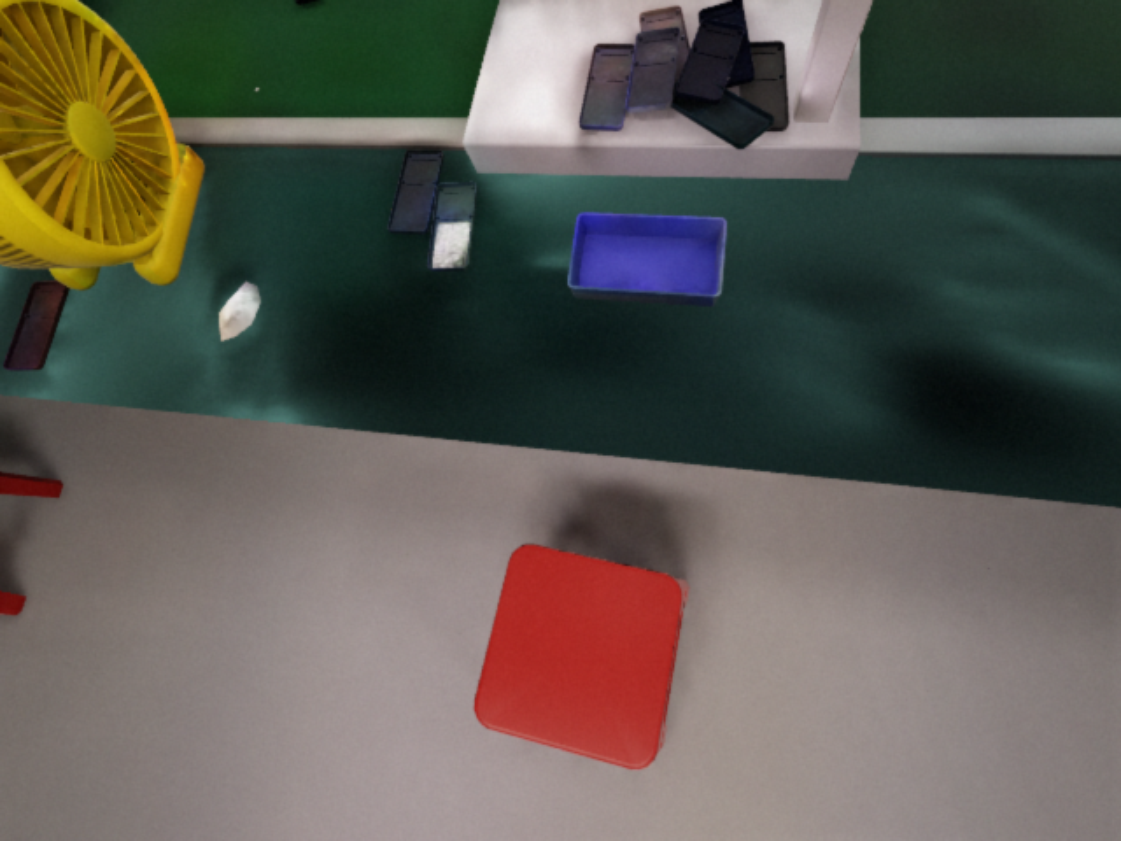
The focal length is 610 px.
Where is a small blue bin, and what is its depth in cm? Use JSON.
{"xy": [650, 244], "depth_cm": 72.0}
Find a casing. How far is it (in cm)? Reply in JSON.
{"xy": [701, 70], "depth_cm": 69.9}
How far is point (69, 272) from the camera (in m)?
0.771
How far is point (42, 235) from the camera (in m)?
0.622
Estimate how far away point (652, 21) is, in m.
0.757
